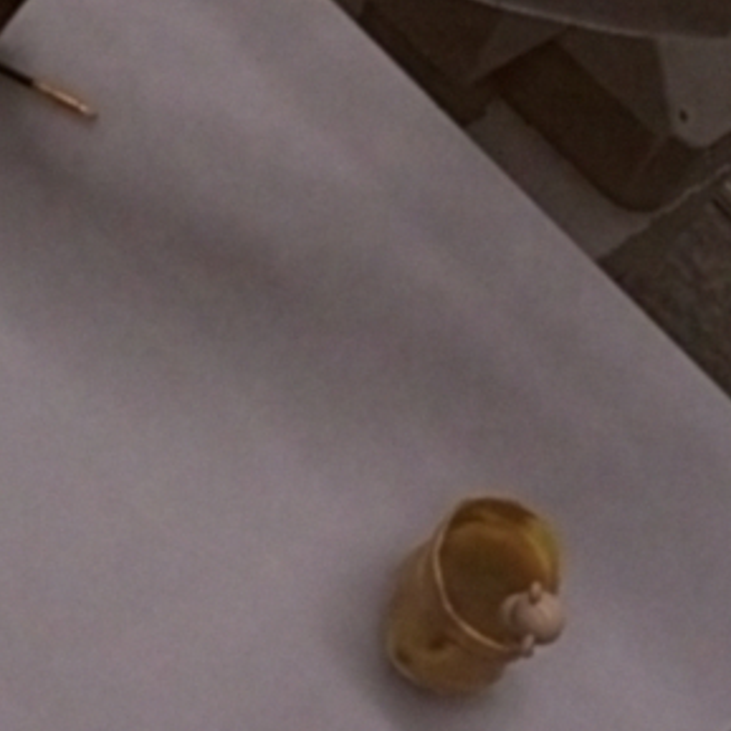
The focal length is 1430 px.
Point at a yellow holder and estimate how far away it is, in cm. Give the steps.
Location: (486, 590)
Opposite edges: (404, 672), (550, 526)
Span in the image = √((550 − 404)² + (672 − 526)²) = 206 px
Real span ≈ 10.6 cm
Distance from the camera = focal length × real span / span in the image = 1430 × 10.6 / 206 = 73.6 cm
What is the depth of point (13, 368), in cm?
79.5
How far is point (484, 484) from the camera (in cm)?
81.4
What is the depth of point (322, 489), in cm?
79.3
